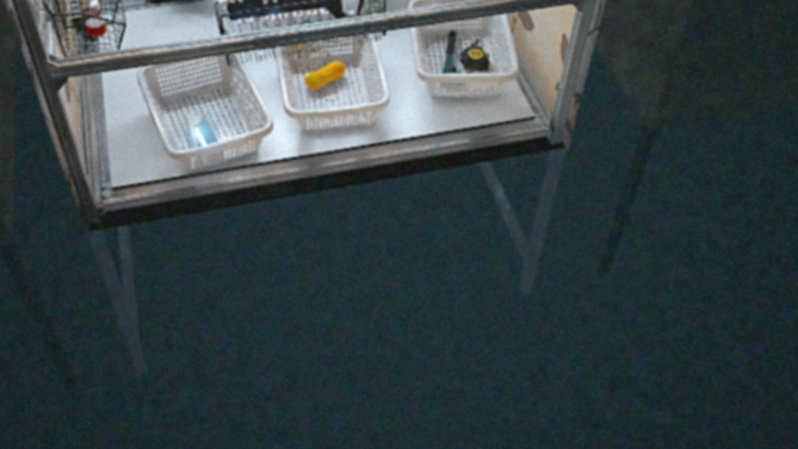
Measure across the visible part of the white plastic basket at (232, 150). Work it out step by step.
True size ≈ 26.9 cm
Edge pixels: (155, 126), (257, 87)
Size in the image = √((257 − 155)² + (126 − 87)²) = 109 px
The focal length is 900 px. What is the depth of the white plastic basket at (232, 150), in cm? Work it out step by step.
Distance from the camera = focal length × true size ÷ size in the image = 900 × 26.9 ÷ 109 = 222.1 cm
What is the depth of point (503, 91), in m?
2.420
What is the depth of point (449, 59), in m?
2.461
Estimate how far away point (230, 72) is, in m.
2.372
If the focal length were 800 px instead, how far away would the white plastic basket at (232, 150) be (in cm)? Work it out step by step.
Distance from the camera = focal length × true size ÷ size in the image = 800 × 26.9 ÷ 109 = 197.4 cm
